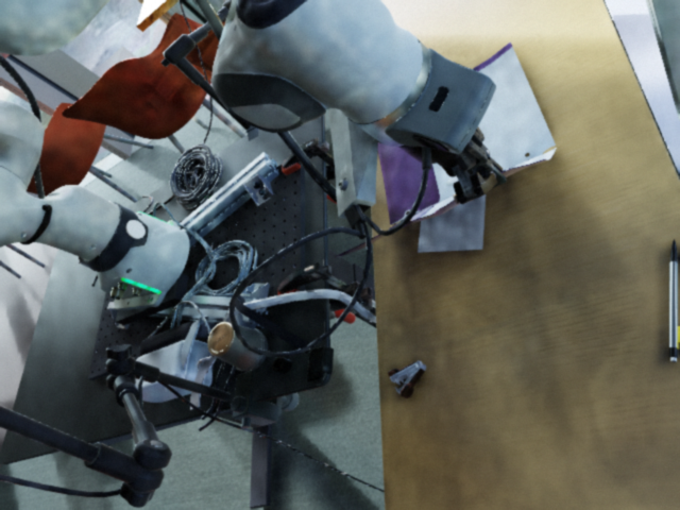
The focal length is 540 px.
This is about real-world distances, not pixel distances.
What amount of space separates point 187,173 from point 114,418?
1.786 ft

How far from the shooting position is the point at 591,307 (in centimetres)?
67.3

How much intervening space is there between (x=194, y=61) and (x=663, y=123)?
1.478 metres

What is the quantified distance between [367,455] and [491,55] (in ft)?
3.882

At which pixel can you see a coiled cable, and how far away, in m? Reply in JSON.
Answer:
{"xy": [179, 177], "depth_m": 1.239}

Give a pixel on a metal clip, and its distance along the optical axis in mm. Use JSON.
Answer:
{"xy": [410, 371], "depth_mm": 772}

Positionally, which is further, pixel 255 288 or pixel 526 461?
pixel 255 288

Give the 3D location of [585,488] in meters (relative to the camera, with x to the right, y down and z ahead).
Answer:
(0.273, 0.259, 0.596)

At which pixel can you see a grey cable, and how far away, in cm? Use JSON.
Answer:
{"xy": [244, 267], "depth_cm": 95.5}

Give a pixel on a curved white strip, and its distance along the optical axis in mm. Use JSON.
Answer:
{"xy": [294, 295], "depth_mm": 840}

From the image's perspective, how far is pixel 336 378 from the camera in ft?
5.949

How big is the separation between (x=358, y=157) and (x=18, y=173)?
1.915ft

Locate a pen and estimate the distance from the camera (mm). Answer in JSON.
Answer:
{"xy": [674, 339], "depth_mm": 596}

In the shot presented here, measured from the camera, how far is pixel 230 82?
446 mm

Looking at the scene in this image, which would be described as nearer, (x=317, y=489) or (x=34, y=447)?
(x=34, y=447)

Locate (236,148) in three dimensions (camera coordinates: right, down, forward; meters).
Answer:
(-0.231, -0.239, 1.198)

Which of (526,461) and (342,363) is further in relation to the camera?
(342,363)

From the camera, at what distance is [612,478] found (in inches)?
23.01

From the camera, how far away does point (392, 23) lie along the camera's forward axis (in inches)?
15.98

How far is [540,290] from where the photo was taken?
72.2 centimetres

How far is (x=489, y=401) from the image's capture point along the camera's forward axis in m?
0.703

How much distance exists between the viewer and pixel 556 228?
2.445 ft
